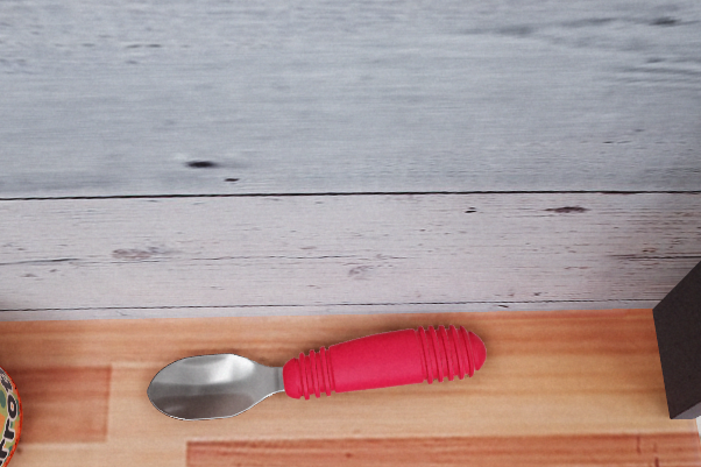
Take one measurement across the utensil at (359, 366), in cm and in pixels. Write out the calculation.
True size ≈ 14.0 cm
Endpoints: (148, 395), (486, 350)
Apparent size = √((486 − 148)² + (395 − 350)²) = 341 px
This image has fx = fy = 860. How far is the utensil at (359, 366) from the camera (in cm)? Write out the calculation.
Distance = focal length × true size / apparent size = 860 × 14.0 / 341 = 35.3 cm
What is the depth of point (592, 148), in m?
0.237
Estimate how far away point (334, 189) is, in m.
0.257
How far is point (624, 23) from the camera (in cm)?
18.5
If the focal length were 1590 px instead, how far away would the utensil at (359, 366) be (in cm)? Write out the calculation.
Distance = focal length × true size / apparent size = 1590 × 14.0 / 341 = 65.3 cm
